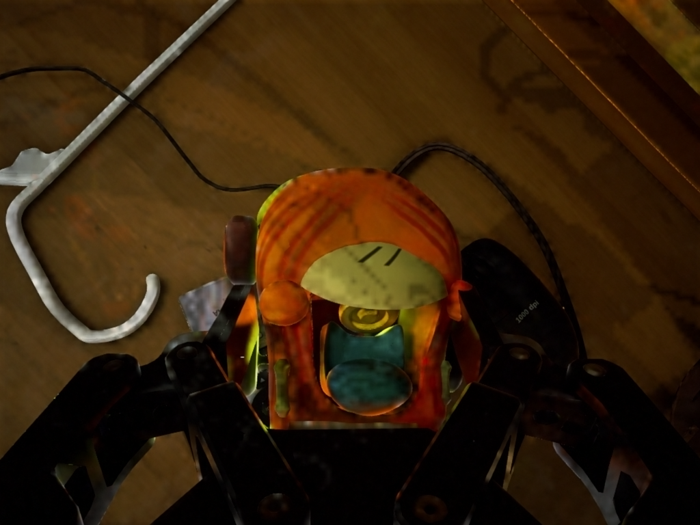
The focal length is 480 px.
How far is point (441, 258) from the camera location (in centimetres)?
16.4

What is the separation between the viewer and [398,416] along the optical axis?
0.525 ft

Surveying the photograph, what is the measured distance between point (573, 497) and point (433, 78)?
0.296m

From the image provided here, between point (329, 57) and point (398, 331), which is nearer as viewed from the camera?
point (398, 331)

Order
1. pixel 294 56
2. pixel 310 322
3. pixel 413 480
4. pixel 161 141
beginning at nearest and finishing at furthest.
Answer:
pixel 413 480 → pixel 310 322 → pixel 161 141 → pixel 294 56

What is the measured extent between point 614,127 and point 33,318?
406 mm

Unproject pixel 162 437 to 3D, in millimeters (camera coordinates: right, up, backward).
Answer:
(-105, -98, -268)

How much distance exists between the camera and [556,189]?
34.6 centimetres

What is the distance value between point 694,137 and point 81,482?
424 mm

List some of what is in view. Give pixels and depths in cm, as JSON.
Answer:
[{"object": "black power cord", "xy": [540, 239], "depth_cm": 33.3}, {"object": "white plastic hanger", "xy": [43, 166], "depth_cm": 27.6}]

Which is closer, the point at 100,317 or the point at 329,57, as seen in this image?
the point at 100,317

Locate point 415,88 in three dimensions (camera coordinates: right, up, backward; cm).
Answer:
(4.6, 12.2, -33.8)

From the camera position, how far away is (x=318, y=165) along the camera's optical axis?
1.030ft

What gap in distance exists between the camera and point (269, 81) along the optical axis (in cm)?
31.8

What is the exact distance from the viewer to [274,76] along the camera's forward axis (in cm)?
31.9

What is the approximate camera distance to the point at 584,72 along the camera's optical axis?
346 millimetres

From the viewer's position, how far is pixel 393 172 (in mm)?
313

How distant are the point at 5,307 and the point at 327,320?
0.651ft
